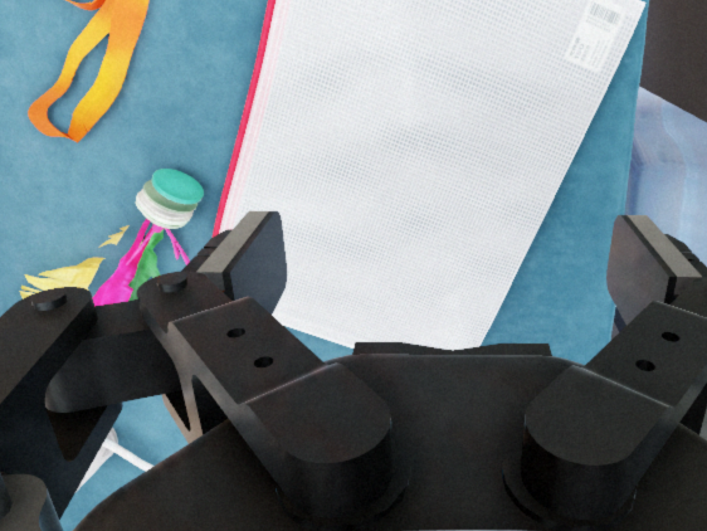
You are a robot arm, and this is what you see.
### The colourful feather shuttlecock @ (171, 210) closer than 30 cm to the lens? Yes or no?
No

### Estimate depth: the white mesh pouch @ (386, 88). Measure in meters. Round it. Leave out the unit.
0.41

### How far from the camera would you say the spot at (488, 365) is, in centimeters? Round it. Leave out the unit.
8

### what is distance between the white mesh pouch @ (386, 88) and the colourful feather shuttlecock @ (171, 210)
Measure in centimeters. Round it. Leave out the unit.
18

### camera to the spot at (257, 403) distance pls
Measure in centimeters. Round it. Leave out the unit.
7

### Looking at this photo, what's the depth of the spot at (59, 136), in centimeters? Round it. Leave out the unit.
48

